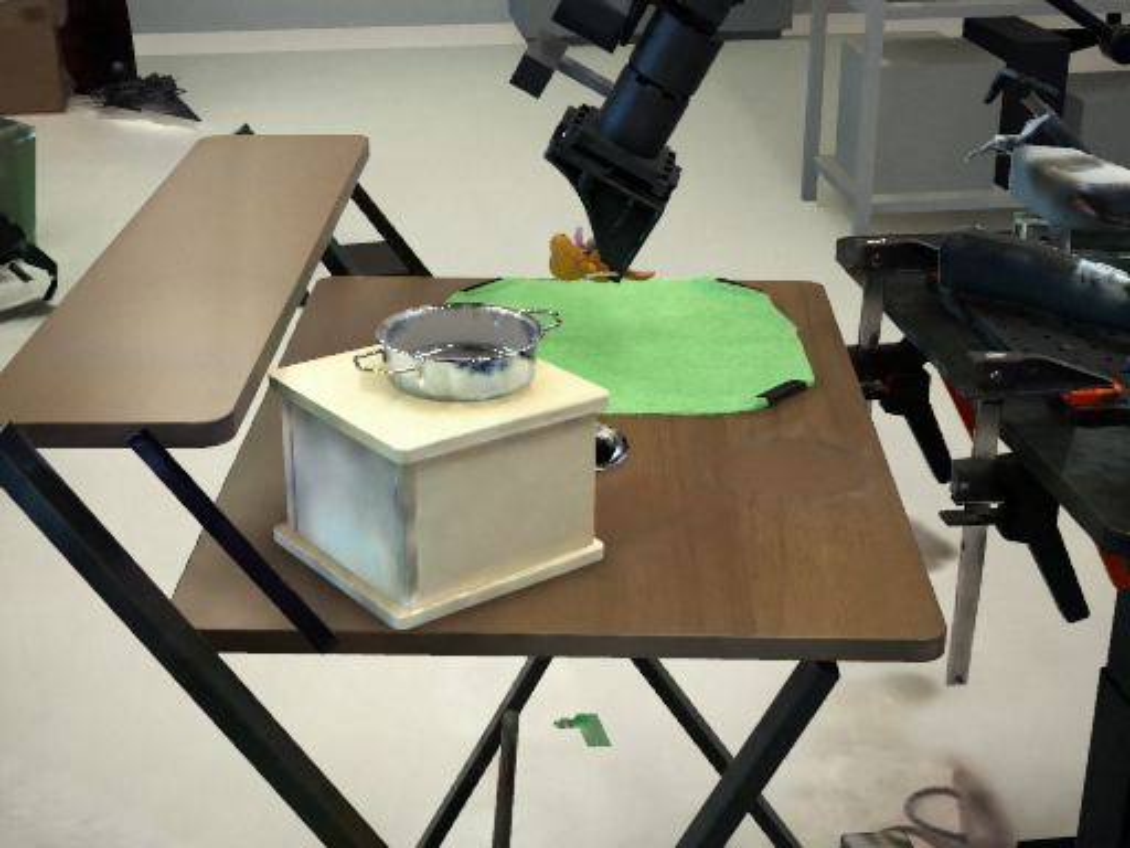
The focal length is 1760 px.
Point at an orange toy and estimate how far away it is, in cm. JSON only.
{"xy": [563, 268], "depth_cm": 137.4}
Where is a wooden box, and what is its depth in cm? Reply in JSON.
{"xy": [480, 528], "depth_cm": 100.8}
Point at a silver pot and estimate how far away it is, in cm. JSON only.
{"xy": [453, 332], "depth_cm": 108.6}
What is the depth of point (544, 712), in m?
2.208
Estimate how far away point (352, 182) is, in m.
1.405
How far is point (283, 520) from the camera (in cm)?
112.3
